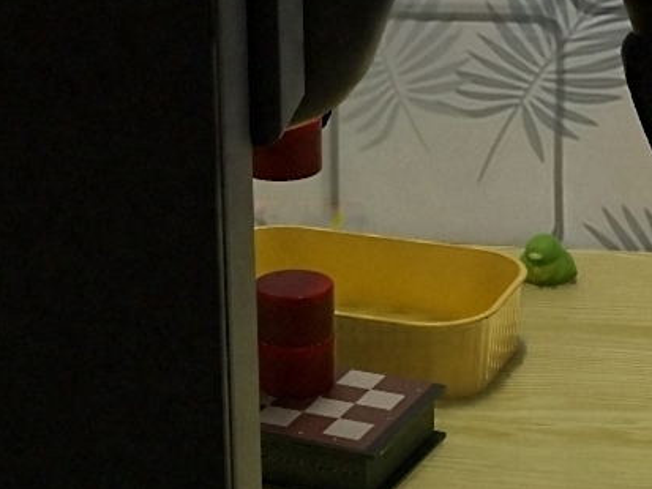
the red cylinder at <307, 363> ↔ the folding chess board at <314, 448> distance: 0.07m
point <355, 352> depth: 1.56m
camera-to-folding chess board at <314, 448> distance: 1.40m
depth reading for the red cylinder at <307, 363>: 1.46m
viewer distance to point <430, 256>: 1.69m
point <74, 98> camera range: 1.05m
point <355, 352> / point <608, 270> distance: 0.32m
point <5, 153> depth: 1.06m
